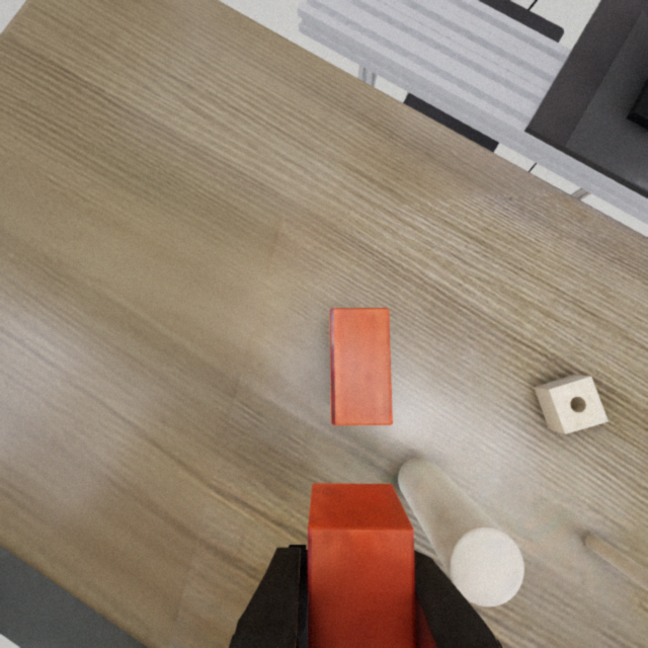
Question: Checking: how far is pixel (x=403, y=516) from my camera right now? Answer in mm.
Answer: 97 millimetres.

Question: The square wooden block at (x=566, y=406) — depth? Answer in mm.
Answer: 205 millimetres.

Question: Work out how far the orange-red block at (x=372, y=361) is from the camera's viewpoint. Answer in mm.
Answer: 166 millimetres.

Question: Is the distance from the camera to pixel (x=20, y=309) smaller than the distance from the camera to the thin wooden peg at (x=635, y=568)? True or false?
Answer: False.

